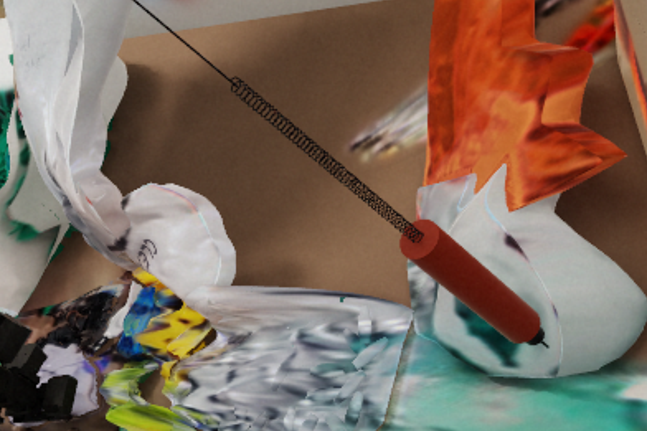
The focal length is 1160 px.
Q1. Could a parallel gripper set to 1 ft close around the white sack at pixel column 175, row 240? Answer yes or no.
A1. yes

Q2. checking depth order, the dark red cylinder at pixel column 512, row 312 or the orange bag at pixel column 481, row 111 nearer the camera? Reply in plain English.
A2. Between the dark red cylinder at pixel column 512, row 312 and the orange bag at pixel column 481, row 111, the one more in the foreground is the dark red cylinder.

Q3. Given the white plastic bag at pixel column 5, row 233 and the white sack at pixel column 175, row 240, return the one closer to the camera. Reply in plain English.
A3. The white plastic bag at pixel column 5, row 233 and the white sack at pixel column 175, row 240 differ in depth, and the closer of them is the white sack.

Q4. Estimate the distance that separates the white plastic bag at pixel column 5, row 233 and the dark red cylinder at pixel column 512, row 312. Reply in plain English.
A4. distance from the white plastic bag at pixel column 5, row 233 to the dark red cylinder at pixel column 512, row 312 is roughly 3 ft

